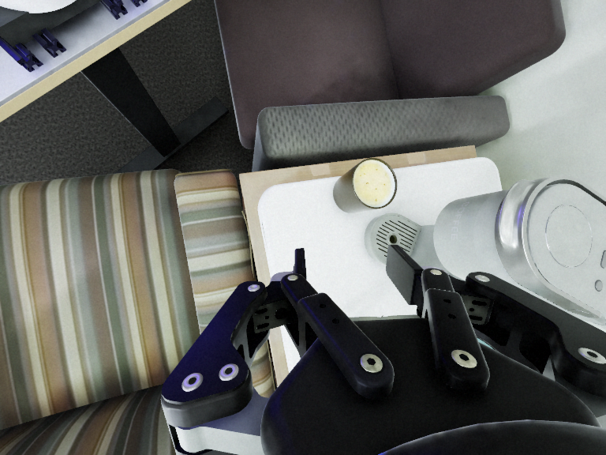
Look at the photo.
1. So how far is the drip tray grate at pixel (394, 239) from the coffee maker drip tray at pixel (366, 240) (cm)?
6.3
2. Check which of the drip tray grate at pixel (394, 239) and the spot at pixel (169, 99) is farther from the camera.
spot at pixel (169, 99)
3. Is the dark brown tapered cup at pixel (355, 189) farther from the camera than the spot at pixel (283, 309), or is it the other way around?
dark brown tapered cup at pixel (355, 189)
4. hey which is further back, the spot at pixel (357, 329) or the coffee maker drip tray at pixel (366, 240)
coffee maker drip tray at pixel (366, 240)
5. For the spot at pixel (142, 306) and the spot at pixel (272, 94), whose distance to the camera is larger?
spot at pixel (272, 94)
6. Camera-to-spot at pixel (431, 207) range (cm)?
55.3
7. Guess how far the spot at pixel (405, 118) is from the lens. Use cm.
62.2
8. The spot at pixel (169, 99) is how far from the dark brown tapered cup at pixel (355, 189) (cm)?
105.8
